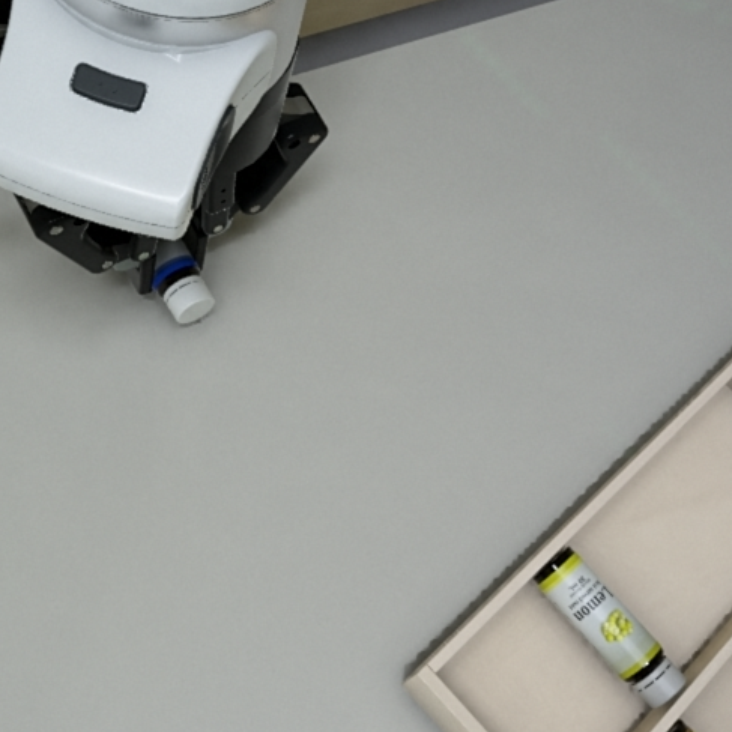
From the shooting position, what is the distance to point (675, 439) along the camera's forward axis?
574mm

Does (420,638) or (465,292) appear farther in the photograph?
(465,292)

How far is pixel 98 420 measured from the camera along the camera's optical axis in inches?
20.14

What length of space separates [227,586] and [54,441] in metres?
0.103

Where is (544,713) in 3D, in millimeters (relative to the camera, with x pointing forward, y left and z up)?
(497, -80, -155)

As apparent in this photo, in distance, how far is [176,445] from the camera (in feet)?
1.690

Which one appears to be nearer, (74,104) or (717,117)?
(74,104)

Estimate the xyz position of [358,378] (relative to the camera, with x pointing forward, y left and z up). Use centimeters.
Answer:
(55.2, 0.4, -0.6)

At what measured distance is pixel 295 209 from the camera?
586 mm

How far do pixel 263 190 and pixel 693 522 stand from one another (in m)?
0.266

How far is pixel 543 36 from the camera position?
2.230 feet

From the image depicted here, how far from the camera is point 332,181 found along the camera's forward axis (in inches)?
23.60

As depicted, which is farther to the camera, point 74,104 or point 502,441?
point 502,441

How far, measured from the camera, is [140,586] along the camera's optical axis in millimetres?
483

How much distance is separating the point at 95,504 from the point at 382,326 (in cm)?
17.0

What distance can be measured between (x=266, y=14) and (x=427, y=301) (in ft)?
0.891

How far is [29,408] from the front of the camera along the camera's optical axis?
506mm

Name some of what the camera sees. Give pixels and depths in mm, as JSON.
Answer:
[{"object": "white bottle", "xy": [624, 627], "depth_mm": 498}]
